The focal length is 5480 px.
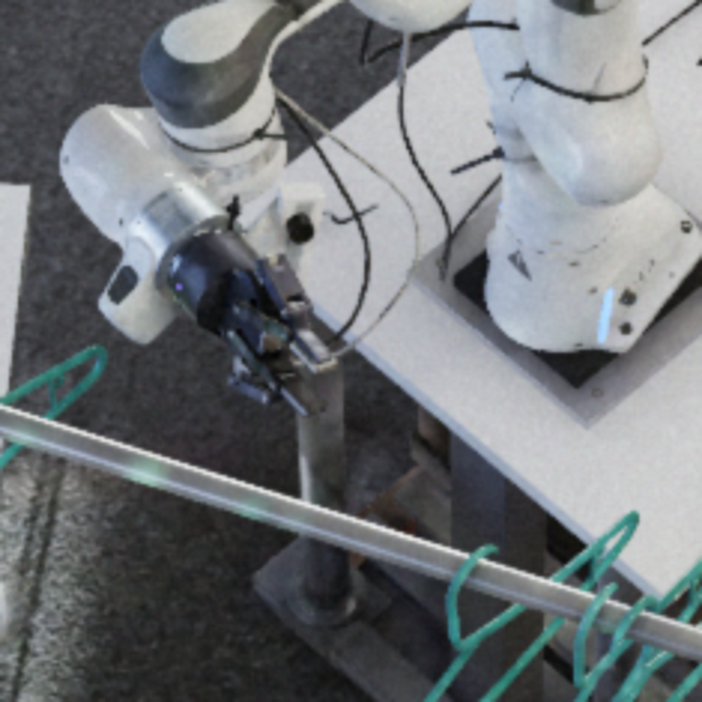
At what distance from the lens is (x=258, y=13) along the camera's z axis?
4466mm

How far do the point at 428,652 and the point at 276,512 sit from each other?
5.694ft

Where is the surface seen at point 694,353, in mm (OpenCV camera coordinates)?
(333, 3, 5314)

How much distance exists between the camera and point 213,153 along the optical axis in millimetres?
4484

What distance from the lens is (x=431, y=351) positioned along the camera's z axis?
17.461 ft

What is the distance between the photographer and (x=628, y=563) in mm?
5184

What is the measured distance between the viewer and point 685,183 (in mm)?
5425

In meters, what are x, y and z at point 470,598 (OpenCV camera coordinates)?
(0.124, 0.257, 5.674)

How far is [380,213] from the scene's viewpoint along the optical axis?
5.413 metres

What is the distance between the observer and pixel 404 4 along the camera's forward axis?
4563 mm

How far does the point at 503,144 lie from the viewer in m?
5.110

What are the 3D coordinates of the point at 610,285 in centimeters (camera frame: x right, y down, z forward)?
(24.8, -6.3, 522.4)

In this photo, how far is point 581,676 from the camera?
4194 millimetres
